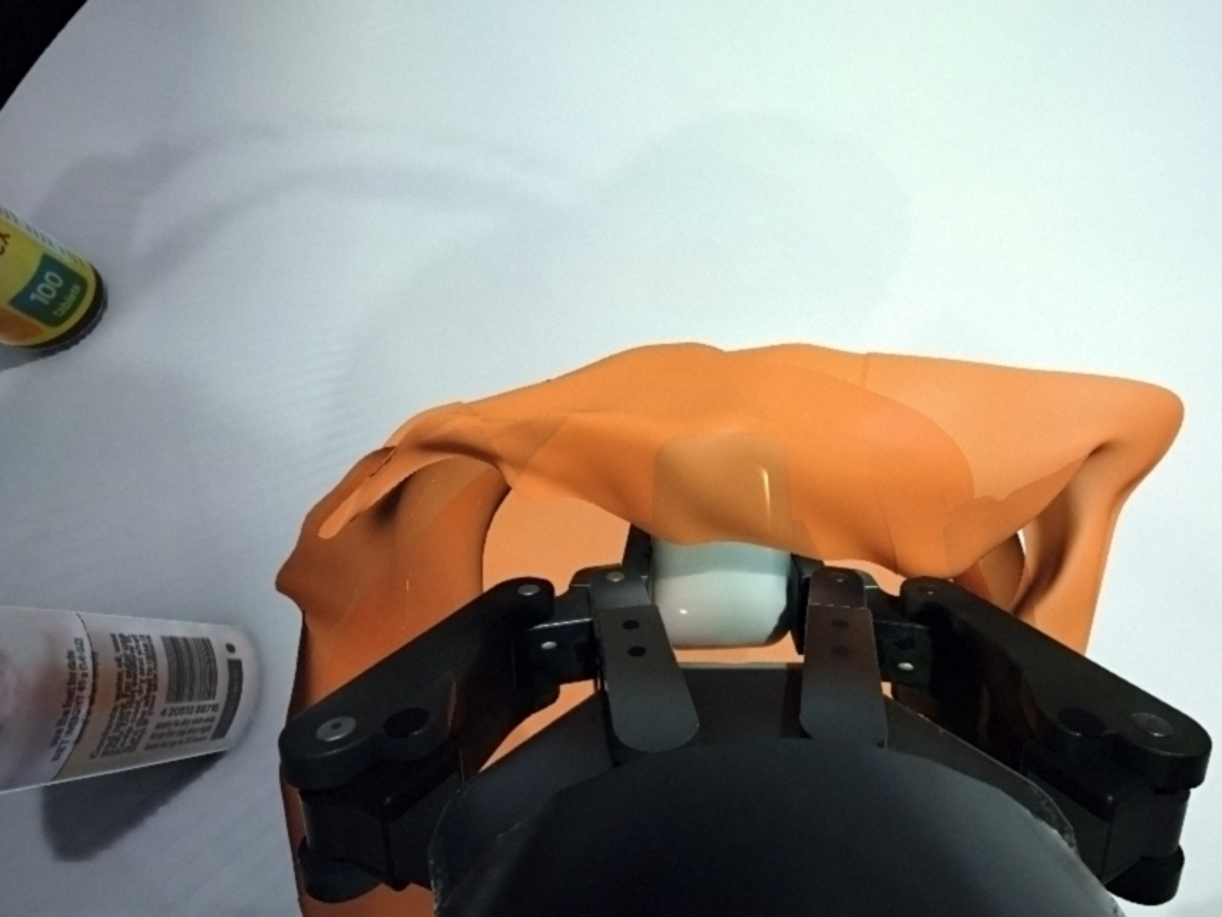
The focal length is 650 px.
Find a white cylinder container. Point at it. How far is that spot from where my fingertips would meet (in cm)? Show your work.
Where the fingertips would meet: pixel (717, 553), depth ≈ 19.1 cm
White cylinder container: pixel (146, 687), depth ≈ 19.8 cm
Ahead = object depth − fingertip depth = 19.8 − 19.1 = 0.7 cm
Right of the fingertips ≈ -17.4 cm
Down from the fingertips ≈ 4.2 cm
Distance = √(ahead² + right² + down²) = √(0.7² + (-17.4)² + 4.2²) = 17.9 cm
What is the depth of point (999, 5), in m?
0.36
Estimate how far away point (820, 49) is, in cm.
34.8
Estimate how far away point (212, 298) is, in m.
0.30
